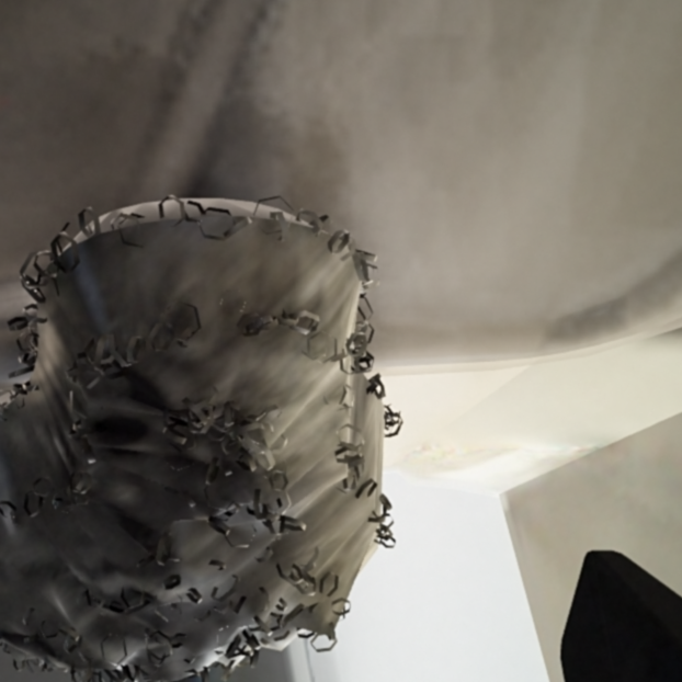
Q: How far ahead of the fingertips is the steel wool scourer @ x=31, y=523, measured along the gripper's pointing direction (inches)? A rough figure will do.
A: 1 in
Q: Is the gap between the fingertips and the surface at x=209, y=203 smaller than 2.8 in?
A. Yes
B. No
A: A
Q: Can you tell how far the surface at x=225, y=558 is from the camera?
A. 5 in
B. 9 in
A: A
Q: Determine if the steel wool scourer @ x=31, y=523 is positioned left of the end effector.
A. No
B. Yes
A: B
